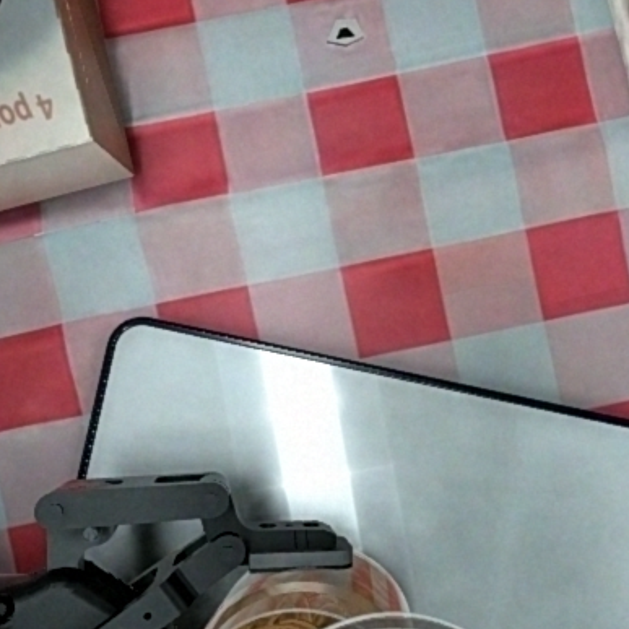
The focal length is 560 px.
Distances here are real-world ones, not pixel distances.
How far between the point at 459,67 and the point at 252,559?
0.22m

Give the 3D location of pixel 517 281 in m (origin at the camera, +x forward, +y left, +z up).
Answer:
(0.242, -0.090, 0.014)

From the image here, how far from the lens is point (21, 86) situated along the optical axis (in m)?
0.23

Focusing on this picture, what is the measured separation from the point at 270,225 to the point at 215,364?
65mm

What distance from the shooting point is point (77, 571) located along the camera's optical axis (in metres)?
0.18

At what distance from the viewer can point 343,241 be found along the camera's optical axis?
0.25 metres

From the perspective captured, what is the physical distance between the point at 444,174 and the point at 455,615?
18.8 centimetres

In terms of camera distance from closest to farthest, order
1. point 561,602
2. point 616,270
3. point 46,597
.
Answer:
point 46,597, point 561,602, point 616,270

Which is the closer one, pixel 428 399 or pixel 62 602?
pixel 62 602

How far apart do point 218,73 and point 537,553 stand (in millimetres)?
250

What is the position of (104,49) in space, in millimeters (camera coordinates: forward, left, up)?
(273, 90, 114)

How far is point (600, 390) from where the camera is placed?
0.761ft

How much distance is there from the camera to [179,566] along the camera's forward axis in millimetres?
185

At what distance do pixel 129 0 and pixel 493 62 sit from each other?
163 mm

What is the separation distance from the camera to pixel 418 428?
0.762ft

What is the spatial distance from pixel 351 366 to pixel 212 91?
0.449 feet

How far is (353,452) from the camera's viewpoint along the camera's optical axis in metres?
0.23

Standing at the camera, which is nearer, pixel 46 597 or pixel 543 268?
pixel 46 597

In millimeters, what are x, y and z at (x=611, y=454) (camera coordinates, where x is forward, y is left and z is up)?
(222, -126, -59)

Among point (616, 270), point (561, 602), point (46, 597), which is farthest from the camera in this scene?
point (616, 270)

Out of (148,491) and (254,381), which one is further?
(254,381)

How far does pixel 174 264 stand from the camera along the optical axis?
0.842ft

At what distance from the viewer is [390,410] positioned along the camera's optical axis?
0.23 metres
